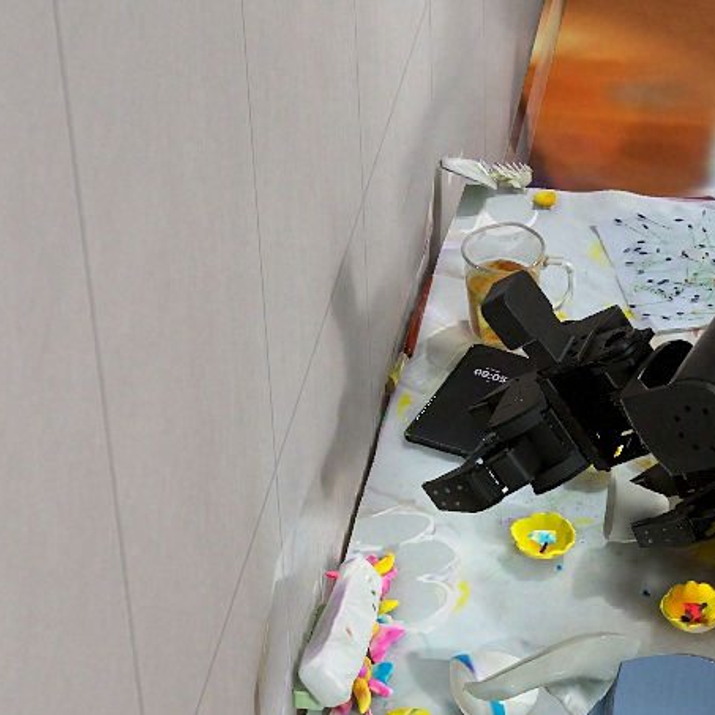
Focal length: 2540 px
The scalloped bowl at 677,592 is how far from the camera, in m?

2.28

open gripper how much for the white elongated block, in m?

0.05

